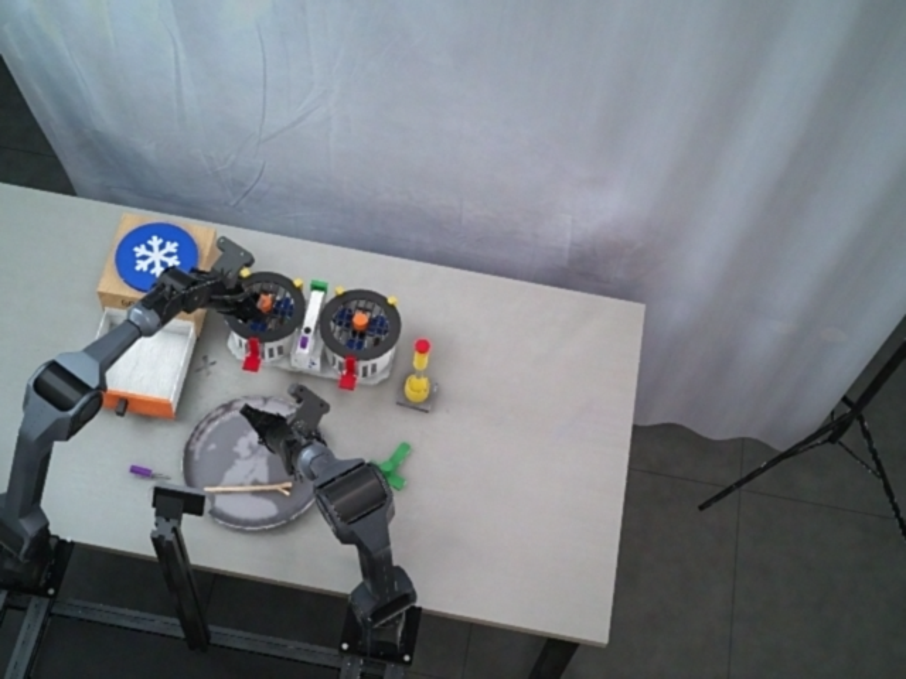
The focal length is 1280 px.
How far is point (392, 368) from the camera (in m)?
2.409
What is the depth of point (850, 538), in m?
3.131
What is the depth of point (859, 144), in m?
2.144
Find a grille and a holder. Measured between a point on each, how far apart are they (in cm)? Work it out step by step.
Grille: pixel (357, 326), depth ≈ 230.9 cm
Holder: pixel (408, 396), depth ≈ 236.2 cm
Gap in the image plane ≈ 15.8 cm
Depth gap = 236.2 − 230.9 = 5.3 cm
Total distance = √(gap in the image plane² + depth gap²) = √(15.8² + 5.3²) = 16.7 cm
